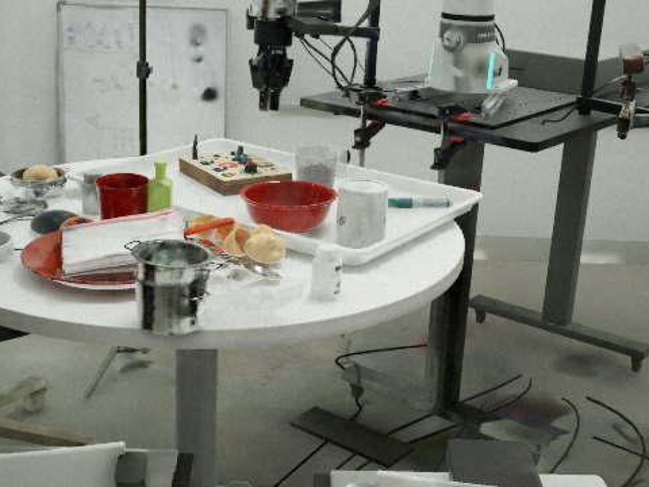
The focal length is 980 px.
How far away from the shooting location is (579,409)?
265.2 centimetres

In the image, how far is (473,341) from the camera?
9.974ft

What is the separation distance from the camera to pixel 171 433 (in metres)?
2.435

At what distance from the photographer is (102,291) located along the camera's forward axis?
4.497 feet

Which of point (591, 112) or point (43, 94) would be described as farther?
point (43, 94)

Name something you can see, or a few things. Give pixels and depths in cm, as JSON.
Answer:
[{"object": "red bowl", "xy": [258, 200], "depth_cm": 170.4}, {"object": "metal pot", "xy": [173, 268], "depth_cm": 120.2}]

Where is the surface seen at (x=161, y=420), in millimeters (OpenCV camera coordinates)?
(-414, 448, 2496)

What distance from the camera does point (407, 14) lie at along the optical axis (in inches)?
135.29

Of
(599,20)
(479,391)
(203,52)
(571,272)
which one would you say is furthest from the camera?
(203,52)

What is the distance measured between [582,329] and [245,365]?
1.014 m

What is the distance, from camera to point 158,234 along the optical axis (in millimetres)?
1391

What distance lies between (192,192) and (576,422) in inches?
51.44

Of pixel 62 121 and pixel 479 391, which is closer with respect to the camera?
pixel 479 391

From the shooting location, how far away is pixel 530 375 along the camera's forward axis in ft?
9.298

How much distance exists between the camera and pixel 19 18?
3415mm

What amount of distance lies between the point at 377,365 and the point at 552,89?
37.16 inches

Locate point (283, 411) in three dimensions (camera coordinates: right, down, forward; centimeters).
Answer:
(-10.8, 44.0, 256.4)

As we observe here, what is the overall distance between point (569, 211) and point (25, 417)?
1608 millimetres
